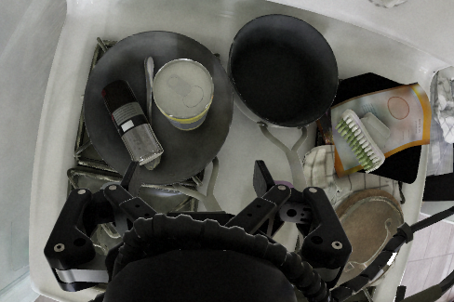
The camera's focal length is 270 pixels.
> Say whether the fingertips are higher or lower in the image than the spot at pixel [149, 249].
Higher.
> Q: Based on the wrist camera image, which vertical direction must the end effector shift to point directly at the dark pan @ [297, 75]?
Up.
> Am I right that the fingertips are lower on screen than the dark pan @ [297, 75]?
Yes.
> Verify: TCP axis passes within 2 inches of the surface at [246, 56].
No.
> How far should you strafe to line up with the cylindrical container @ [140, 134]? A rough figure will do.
Left 3 inches.
